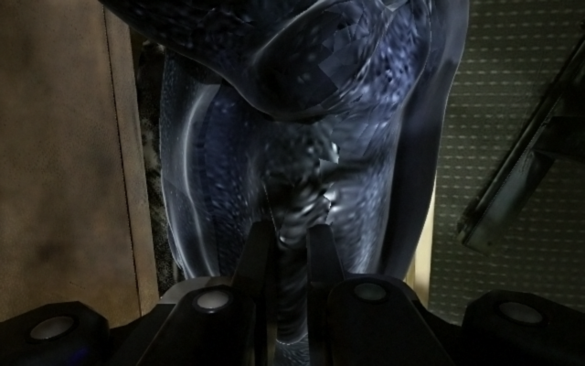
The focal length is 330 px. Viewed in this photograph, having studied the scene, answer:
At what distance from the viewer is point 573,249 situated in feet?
2.702

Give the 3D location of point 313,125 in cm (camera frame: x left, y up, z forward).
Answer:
(-0.6, 1.5, 8.7)

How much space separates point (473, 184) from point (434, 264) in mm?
239

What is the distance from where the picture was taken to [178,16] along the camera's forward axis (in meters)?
0.080

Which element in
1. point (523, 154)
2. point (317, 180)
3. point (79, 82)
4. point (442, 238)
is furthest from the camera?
point (442, 238)

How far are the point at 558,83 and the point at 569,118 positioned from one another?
11.9 cm

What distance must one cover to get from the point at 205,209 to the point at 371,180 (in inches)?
2.85

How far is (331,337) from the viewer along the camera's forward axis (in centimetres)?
4.3

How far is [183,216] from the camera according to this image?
158mm

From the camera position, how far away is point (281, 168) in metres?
0.090

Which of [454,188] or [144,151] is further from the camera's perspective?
[454,188]

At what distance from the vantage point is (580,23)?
0.726 meters

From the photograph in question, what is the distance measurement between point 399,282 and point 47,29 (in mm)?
348

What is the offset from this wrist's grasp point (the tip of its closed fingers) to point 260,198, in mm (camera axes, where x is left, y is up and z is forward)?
(9, 17, 3)

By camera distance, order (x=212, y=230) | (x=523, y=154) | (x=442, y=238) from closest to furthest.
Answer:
(x=212, y=230), (x=523, y=154), (x=442, y=238)

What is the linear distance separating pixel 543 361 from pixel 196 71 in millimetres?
149

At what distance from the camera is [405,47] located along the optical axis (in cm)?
8.5

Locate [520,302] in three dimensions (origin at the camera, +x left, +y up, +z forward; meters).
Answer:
(-0.031, -0.016, 0.044)

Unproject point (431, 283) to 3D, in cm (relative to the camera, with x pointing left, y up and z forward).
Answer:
(-38.5, -27.6, 89.7)

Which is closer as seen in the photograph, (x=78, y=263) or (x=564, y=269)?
(x=78, y=263)

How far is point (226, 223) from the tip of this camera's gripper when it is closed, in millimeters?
41

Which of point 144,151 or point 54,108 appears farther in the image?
point 144,151

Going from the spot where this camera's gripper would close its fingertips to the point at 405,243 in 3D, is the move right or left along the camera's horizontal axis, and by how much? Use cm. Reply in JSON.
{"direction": "right", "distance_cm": 4.8}

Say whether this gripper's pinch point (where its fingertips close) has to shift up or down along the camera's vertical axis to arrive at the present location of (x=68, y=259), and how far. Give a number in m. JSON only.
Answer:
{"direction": "down", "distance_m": 0.049}

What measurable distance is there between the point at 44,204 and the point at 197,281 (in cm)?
28.7

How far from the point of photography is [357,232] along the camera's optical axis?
0.093 m

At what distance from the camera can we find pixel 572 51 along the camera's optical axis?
73.9cm
